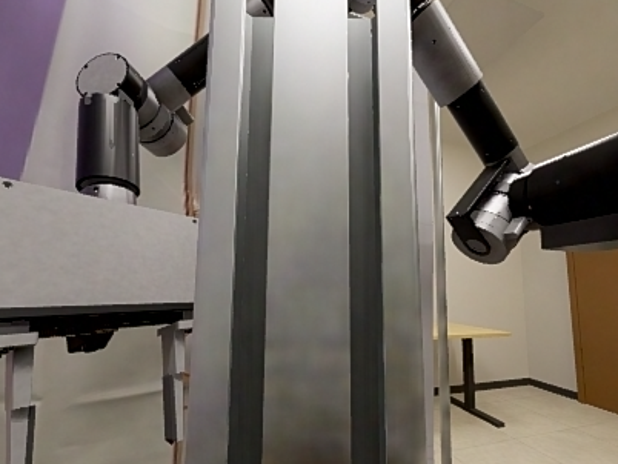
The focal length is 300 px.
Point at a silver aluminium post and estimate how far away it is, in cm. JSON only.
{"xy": [286, 367], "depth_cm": 7.4}
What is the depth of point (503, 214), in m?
0.414
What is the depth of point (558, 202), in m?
0.347
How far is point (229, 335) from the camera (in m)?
0.075
